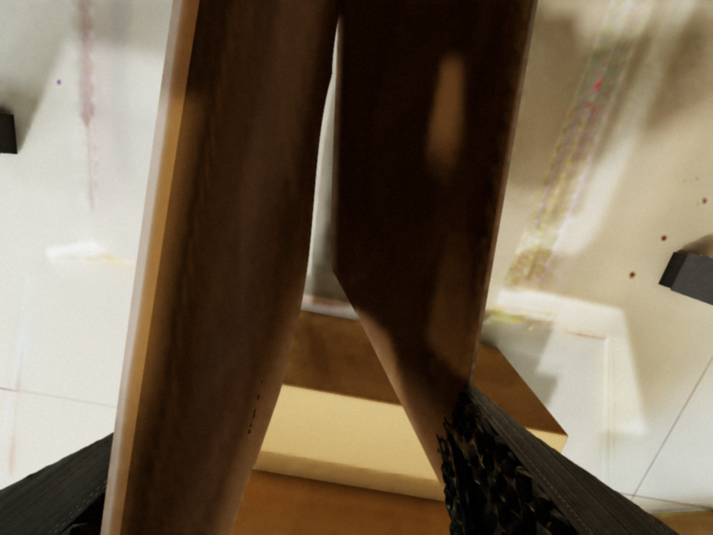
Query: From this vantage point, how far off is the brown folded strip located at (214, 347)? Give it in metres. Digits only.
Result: 0.034
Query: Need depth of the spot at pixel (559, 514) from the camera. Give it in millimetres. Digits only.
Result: 42
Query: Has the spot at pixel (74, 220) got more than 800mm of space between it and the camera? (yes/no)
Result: no
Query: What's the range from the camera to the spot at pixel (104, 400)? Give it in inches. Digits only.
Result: 15.9
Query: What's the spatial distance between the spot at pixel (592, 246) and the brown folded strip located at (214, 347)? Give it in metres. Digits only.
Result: 0.410
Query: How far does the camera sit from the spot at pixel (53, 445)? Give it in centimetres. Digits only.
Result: 42.5
